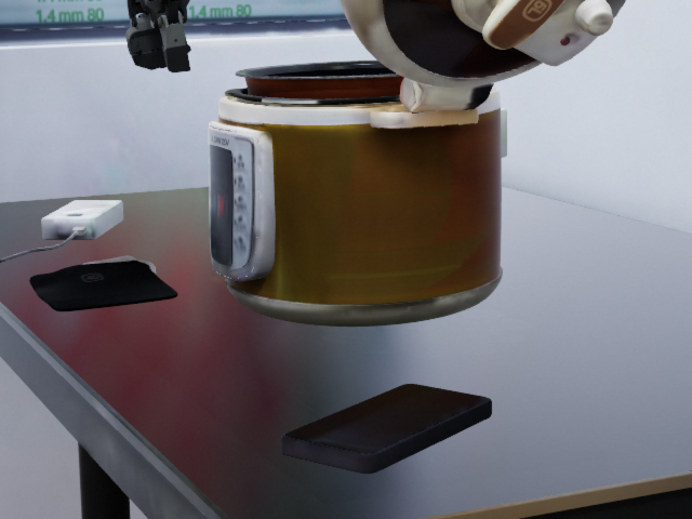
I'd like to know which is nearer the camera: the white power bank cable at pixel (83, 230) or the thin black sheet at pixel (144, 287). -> The thin black sheet.
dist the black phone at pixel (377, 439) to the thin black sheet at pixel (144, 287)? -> About 0.60 m, straight-line.
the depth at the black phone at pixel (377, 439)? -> Close to 1.05 m.
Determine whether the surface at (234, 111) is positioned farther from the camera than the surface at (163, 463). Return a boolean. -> True
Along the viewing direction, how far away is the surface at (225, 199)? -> The surface at (225, 199) sits about 1.42 m away.
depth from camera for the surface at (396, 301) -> Approximately 1.39 m.
